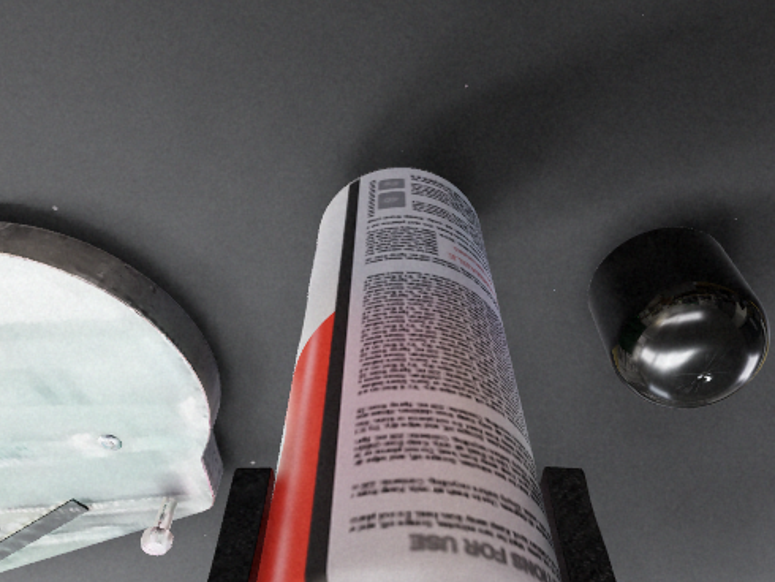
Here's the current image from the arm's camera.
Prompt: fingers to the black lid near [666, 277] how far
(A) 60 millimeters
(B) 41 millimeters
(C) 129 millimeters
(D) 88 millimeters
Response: C

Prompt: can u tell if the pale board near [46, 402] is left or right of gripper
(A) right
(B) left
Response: B

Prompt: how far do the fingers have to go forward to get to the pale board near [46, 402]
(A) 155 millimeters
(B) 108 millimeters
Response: B

